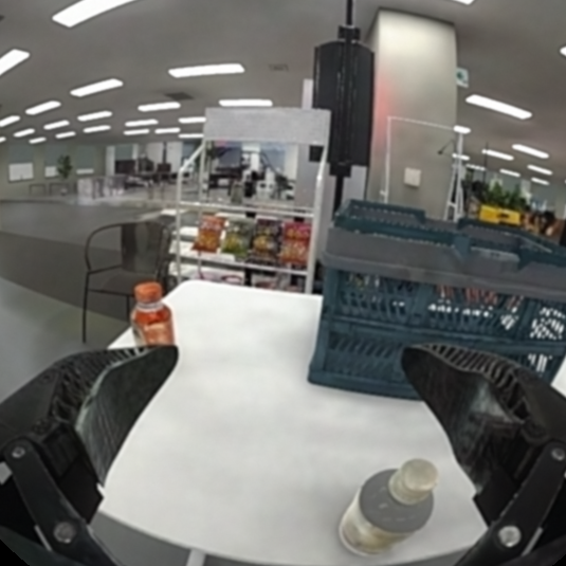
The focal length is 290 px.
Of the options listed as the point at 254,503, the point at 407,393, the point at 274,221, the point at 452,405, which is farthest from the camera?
the point at 274,221

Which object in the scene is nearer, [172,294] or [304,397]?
[304,397]

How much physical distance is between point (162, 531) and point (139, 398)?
0.23m

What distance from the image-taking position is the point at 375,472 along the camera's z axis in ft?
0.90

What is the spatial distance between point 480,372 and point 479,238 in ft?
1.98

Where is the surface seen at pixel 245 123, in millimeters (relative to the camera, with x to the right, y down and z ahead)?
(-204, -841, 1340)

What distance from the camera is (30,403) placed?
0.170 ft

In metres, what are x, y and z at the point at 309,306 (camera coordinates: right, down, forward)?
(0.061, 0.054, 0.662)

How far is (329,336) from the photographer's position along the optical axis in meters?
0.39

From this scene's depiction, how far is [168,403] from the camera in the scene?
35.1 centimetres

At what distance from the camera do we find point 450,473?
0.26 meters

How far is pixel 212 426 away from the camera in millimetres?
327

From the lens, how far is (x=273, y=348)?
50.1cm

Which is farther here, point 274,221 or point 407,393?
point 274,221

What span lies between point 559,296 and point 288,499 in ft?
1.39

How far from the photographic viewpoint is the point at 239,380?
0.42 metres

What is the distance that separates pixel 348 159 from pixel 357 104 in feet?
1.00
